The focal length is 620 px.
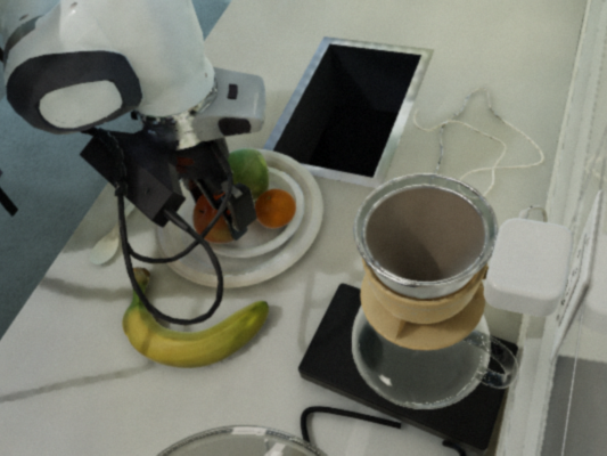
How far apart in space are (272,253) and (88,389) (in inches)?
10.66

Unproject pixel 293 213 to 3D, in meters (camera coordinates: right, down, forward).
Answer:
(-0.013, -0.018, 0.782)

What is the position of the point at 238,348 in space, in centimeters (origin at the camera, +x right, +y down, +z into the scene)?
(-7.4, 13.8, 70.5)

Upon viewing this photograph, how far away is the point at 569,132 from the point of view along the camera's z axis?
700 millimetres

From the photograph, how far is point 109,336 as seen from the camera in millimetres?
743

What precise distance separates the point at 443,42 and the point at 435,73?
0.07 metres

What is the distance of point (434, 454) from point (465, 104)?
0.49 meters

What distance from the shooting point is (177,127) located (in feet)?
1.93

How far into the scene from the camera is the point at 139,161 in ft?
1.99

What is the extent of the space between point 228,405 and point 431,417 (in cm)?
21.7

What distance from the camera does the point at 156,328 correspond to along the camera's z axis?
70.8 cm

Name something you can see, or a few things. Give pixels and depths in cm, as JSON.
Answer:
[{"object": "coffee filter", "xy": [454, 236], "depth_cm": 51.8}, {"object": "orange fruit", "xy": [280, 211], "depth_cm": 76.8}, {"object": "cream spoon", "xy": [106, 243], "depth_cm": 82.4}, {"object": "banana", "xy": [220, 341], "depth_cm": 68.5}]

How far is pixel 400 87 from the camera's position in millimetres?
1034

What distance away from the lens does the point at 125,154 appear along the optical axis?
0.61 metres

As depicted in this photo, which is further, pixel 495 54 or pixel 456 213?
pixel 495 54

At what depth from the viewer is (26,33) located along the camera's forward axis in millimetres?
514

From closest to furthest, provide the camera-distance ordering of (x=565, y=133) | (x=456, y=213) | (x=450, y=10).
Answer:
1. (x=456, y=213)
2. (x=565, y=133)
3. (x=450, y=10)

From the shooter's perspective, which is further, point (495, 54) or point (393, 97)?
point (393, 97)
